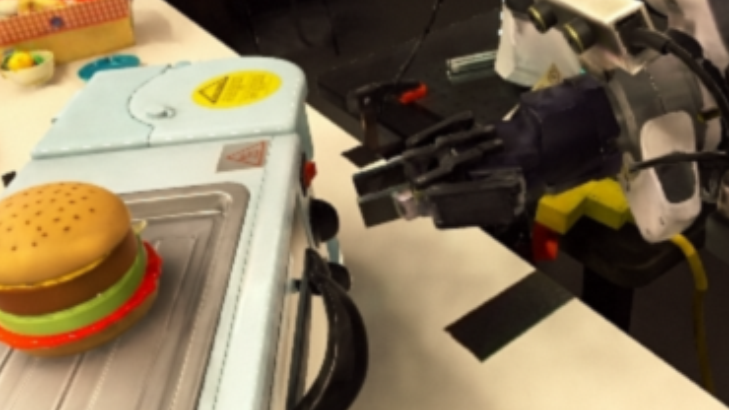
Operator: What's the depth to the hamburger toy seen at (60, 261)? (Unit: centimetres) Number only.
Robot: 28.3
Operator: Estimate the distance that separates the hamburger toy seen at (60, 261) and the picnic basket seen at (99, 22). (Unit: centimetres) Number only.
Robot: 102.8
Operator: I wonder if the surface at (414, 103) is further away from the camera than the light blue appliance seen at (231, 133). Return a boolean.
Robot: true
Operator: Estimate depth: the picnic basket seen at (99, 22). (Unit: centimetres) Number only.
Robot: 119.7
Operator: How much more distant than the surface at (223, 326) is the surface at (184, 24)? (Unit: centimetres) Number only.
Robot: 103.3
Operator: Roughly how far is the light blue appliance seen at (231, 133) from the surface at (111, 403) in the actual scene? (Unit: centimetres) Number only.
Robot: 20.9
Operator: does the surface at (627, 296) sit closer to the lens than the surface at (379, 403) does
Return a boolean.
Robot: false
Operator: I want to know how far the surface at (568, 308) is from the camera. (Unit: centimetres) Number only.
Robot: 54.4
